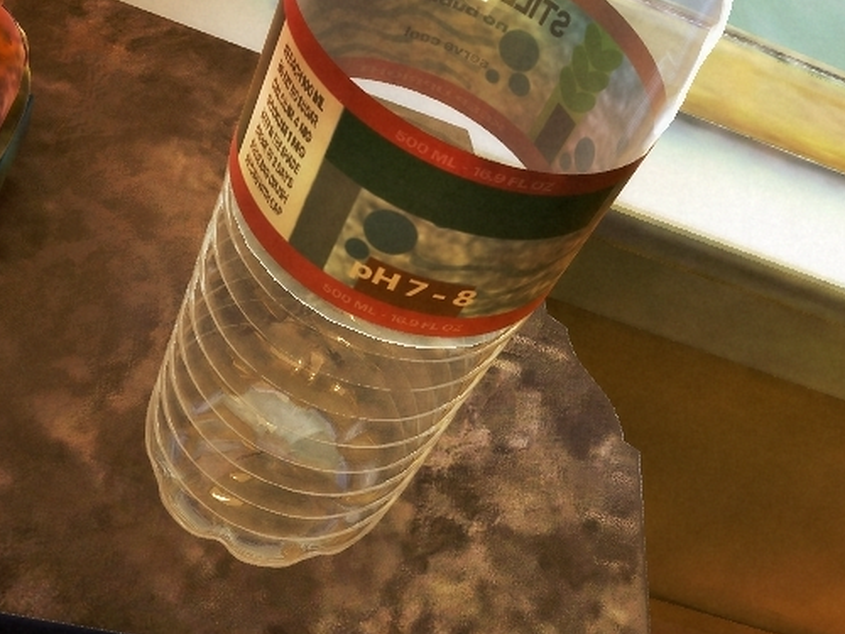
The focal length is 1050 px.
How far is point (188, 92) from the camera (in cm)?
33.5
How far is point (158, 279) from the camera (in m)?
0.281
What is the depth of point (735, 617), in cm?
81.5
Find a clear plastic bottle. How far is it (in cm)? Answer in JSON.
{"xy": [401, 73], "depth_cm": 13.9}
